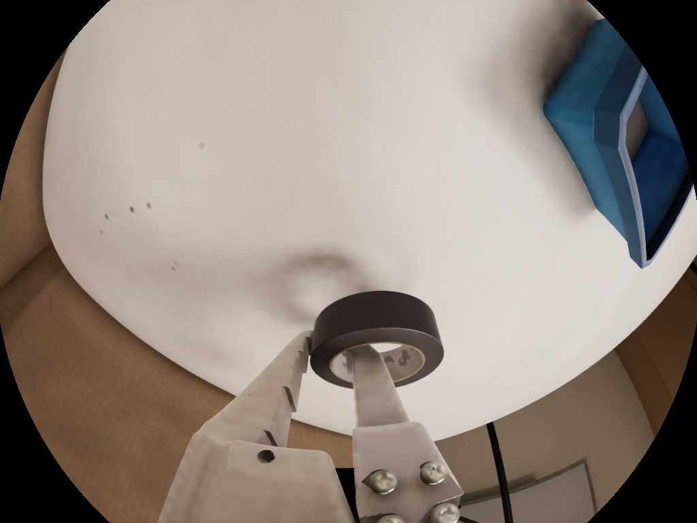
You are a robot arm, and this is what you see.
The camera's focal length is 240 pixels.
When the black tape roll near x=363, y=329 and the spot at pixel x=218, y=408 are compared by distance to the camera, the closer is the black tape roll near x=363, y=329.
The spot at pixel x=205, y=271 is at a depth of 5.4 in.
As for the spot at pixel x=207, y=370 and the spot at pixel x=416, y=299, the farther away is the spot at pixel x=207, y=370.
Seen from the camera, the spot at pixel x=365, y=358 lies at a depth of 3.4 in.
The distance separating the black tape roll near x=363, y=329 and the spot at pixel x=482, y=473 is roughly 69.6 in.
